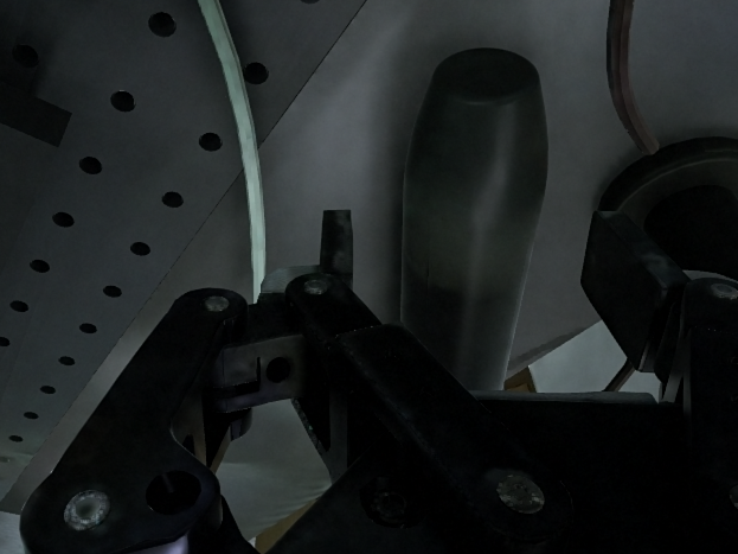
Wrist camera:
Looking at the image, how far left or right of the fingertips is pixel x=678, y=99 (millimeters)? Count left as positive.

-65

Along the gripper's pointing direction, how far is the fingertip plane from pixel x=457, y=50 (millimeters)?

30

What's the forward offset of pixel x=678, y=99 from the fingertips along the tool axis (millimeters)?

39

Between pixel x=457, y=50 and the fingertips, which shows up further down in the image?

the fingertips

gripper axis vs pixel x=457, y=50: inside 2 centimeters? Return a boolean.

false

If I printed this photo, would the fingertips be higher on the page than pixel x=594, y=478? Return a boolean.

true

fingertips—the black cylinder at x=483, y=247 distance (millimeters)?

11

